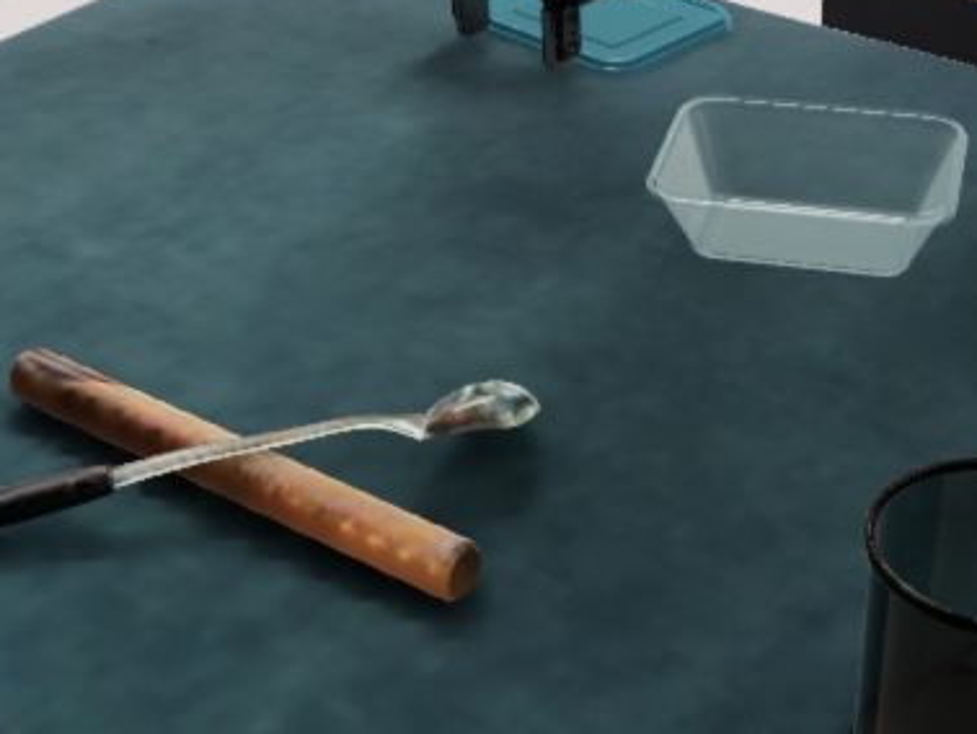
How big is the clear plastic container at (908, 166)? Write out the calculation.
Actual size ≈ 14.4 cm
Edges: (651, 171), (958, 198)
Size in pixels = √((958 − 651)² + (198 − 171)²) = 308 px
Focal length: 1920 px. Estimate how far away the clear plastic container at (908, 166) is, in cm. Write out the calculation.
Depth = focal length × actual size ÷ size in pixels = 1920 × 14.4 ÷ 308 = 89.8 cm
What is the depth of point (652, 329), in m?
0.887
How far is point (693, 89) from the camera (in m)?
1.103
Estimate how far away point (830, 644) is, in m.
0.702
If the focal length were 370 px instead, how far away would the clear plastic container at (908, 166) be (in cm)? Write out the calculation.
Depth = focal length × actual size ÷ size in pixels = 370 × 14.4 ÷ 308 = 17.3 cm
